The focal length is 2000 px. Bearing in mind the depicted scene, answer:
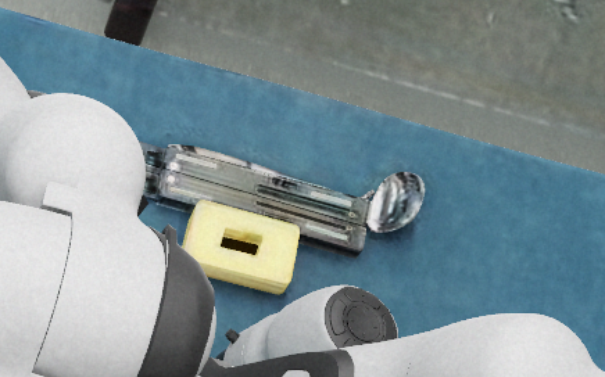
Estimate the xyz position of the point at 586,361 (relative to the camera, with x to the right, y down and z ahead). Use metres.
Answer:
(0.192, 0.117, 1.355)

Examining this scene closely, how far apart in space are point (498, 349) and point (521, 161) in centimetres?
87.4

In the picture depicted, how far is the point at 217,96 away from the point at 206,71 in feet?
0.104

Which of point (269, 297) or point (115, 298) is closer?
point (115, 298)

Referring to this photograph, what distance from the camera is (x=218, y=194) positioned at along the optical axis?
204.5cm

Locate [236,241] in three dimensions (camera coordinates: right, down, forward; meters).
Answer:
(-0.067, 0.054, 2.032)

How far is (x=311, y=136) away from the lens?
2.134 m

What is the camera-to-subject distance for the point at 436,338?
1404mm

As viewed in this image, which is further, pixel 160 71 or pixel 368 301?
pixel 160 71

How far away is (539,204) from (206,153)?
37.4cm

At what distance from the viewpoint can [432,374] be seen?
1.379 m

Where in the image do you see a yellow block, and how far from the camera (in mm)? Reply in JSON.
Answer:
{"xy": [257, 261], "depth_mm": 2011}

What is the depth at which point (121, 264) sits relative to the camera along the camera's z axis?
1.242m

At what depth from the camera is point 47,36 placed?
210.3 centimetres

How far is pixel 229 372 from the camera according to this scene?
1.560 meters

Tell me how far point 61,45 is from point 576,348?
0.906m

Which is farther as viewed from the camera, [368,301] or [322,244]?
[322,244]

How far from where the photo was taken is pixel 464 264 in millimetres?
2111

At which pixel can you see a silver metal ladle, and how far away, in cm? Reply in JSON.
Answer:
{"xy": [397, 198], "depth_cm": 211.9}
